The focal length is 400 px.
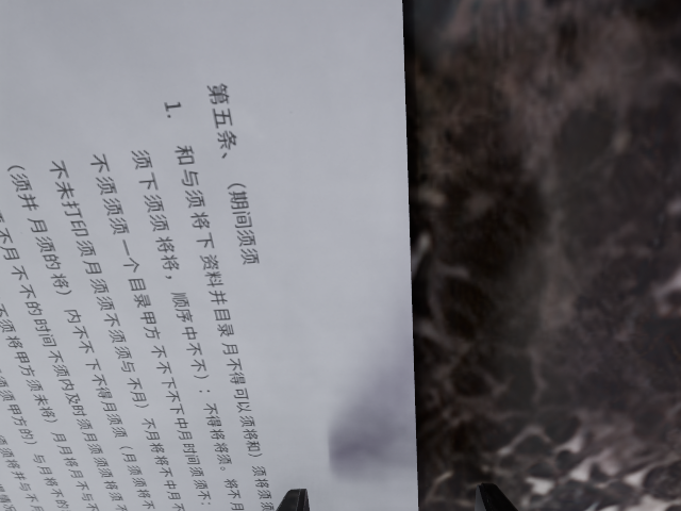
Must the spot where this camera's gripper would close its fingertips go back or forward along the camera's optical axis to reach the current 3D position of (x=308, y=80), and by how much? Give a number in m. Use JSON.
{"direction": "back", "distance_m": 0.024}

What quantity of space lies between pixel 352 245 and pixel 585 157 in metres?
0.046

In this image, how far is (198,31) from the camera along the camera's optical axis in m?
0.067

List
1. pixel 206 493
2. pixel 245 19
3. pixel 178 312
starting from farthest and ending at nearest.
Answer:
pixel 206 493 → pixel 178 312 → pixel 245 19

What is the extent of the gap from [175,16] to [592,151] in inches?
3.01

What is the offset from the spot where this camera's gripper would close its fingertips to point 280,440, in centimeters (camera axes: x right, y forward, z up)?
(-2.6, 0.8, 1.2)

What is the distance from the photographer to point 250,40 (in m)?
0.067

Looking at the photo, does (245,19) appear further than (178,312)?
No

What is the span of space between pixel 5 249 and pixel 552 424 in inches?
5.12

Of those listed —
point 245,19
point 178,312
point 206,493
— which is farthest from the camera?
point 206,493

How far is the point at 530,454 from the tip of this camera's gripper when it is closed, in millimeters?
39

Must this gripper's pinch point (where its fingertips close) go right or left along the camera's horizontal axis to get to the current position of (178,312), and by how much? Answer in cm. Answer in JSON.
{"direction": "left", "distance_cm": 4.7}

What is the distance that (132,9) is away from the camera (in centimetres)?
6.6

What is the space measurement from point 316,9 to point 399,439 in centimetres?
9.3

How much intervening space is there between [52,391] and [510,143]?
0.388ft

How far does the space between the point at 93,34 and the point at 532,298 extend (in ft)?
0.317

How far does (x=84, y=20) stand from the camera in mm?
67

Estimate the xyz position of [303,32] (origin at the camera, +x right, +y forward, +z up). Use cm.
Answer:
(-0.6, 6.6, 3.7)

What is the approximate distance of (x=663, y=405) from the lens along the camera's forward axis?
0.307 ft

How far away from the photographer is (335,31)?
0.066 meters

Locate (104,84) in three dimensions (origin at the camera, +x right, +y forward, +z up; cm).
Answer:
(-4.2, 7.1, 3.0)

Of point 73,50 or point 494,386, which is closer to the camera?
point 73,50

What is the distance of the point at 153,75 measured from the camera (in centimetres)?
7.0

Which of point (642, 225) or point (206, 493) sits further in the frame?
point (206, 493)

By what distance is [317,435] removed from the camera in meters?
0.099

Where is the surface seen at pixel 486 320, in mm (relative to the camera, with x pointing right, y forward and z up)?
(32, 88, -14)

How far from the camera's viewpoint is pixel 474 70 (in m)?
0.069
